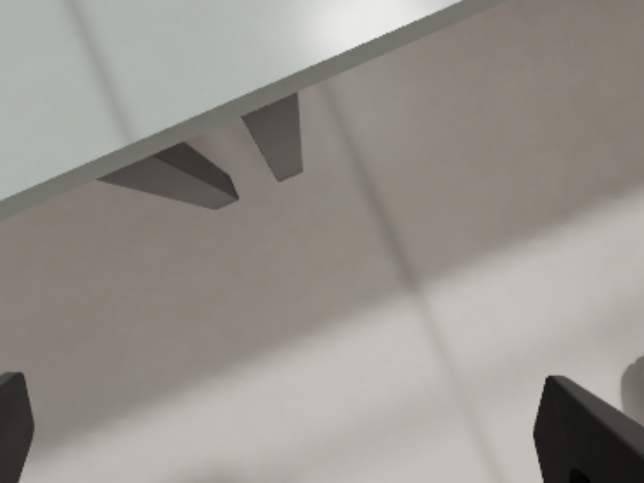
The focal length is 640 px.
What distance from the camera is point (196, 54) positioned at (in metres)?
0.177

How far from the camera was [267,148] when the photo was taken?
1.829 ft

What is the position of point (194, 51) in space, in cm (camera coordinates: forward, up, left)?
(17.7, 5.4, 3.6)

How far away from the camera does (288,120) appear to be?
471mm

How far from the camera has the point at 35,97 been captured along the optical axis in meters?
0.176

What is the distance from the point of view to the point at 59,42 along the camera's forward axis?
17.6 cm

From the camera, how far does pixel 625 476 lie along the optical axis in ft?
0.282

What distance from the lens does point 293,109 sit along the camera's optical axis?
0.441 metres

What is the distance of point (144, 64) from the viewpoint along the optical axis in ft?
0.579

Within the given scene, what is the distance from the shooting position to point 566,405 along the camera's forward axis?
0.103 metres
